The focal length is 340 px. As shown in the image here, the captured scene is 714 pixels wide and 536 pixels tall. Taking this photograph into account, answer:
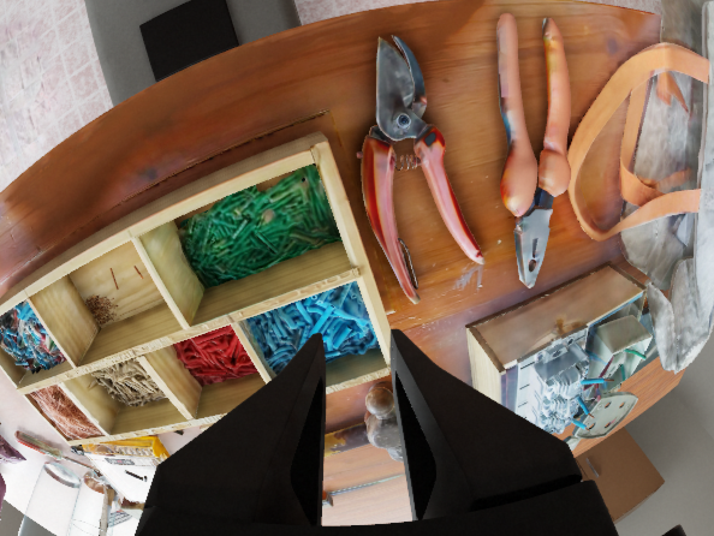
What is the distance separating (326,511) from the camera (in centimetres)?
40.3

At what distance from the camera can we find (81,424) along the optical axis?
18.7 centimetres

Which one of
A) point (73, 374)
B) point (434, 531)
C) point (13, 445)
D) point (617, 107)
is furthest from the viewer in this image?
point (13, 445)

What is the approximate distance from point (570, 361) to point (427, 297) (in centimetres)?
12.4

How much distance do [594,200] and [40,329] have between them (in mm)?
440

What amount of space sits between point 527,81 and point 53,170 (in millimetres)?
325

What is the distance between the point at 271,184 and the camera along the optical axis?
7.16 inches

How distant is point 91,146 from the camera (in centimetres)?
16.0

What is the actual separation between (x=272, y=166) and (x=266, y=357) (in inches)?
4.38

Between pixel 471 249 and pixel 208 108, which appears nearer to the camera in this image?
pixel 208 108

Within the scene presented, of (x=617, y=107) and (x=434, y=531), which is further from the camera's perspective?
(x=617, y=107)

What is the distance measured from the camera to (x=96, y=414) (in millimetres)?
191

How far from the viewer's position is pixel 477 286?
257mm

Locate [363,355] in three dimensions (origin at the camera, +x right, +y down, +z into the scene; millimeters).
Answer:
(4, 55, 210)

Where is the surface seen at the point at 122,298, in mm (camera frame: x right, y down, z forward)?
(-161, 20, 195)

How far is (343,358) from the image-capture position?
0.212 m

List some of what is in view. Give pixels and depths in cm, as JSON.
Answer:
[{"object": "pruning shears", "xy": [393, 118], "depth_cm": 17.9}, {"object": "tote bag", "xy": [678, 137], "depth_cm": 21.6}, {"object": "pliers", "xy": [553, 184], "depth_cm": 20.2}]

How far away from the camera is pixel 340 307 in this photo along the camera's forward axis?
0.185 meters
